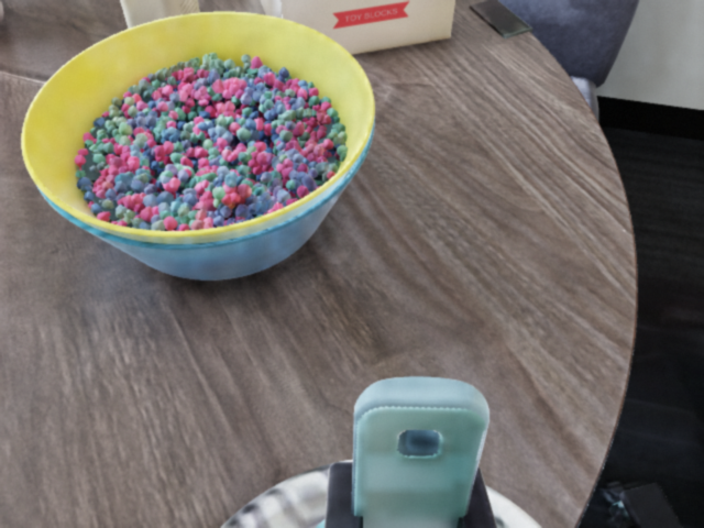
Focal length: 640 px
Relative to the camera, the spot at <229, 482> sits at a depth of 28.2 cm.
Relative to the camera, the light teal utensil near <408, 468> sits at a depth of 11.0 cm.
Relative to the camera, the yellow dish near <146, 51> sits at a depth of 37.6 cm.
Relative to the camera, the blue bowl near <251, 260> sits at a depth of 31.5 cm.
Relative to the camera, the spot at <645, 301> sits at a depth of 158.6 cm.
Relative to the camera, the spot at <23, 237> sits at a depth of 37.0 cm.
